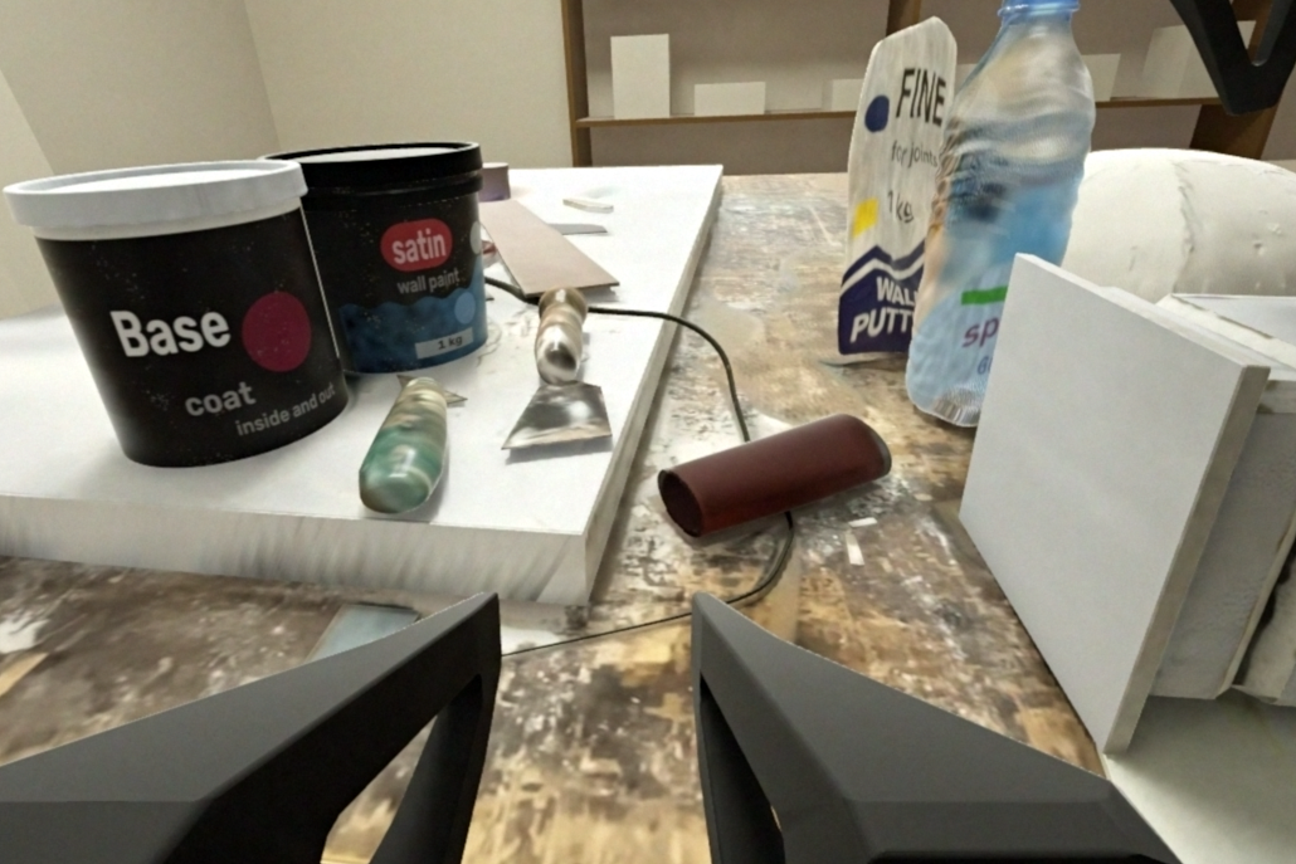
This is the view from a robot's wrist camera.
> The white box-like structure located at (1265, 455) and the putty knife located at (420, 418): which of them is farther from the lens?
putty knife
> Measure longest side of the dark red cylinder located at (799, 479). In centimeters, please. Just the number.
11
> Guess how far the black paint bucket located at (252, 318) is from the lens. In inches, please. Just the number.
12
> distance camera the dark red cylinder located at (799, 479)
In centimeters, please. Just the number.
30
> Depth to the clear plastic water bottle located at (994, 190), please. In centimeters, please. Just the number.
33
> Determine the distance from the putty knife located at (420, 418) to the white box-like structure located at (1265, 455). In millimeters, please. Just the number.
283
